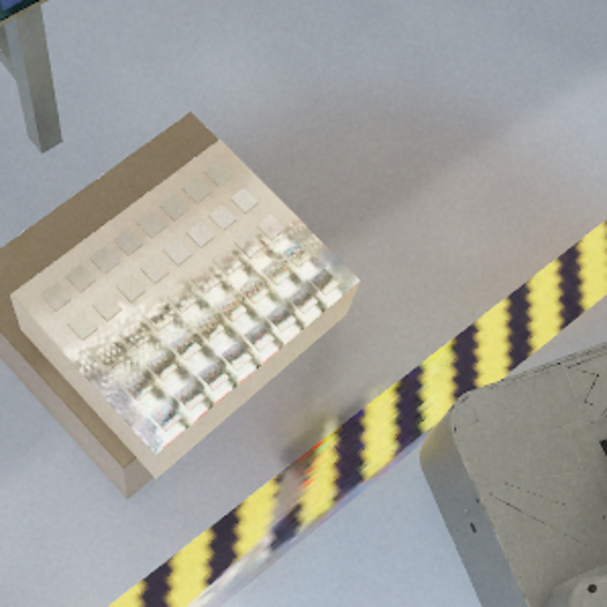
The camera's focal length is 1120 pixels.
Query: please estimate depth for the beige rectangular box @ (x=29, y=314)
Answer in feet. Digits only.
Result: 4.6
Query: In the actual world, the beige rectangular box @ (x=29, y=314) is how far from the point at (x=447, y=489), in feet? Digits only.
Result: 2.0
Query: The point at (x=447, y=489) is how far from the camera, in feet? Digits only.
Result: 5.1
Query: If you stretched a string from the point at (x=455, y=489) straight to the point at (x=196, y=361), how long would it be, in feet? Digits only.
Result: 1.3
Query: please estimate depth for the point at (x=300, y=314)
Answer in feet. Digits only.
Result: 4.8
